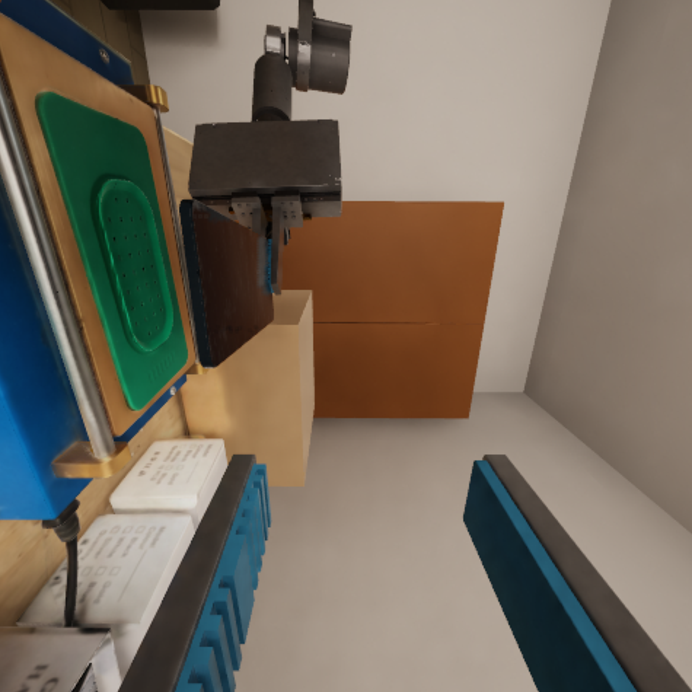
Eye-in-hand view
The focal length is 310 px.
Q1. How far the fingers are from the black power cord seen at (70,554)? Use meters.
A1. 0.262 meters from the fingertips.

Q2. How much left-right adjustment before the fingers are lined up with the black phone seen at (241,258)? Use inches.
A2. Just about 2.7 inches left.

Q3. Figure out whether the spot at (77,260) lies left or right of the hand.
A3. Hmm, left.

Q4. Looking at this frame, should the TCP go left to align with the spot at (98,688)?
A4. yes

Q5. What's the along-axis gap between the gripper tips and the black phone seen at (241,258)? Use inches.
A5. Still 5.3 inches.

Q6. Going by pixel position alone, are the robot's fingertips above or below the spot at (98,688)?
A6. In the photo, the robot's fingertips are above the spot at (98,688).

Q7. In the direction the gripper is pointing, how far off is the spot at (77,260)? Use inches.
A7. Something like 3.9 inches.

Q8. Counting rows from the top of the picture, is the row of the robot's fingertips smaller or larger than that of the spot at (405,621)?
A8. The row number is smaller for the robot's fingertips.

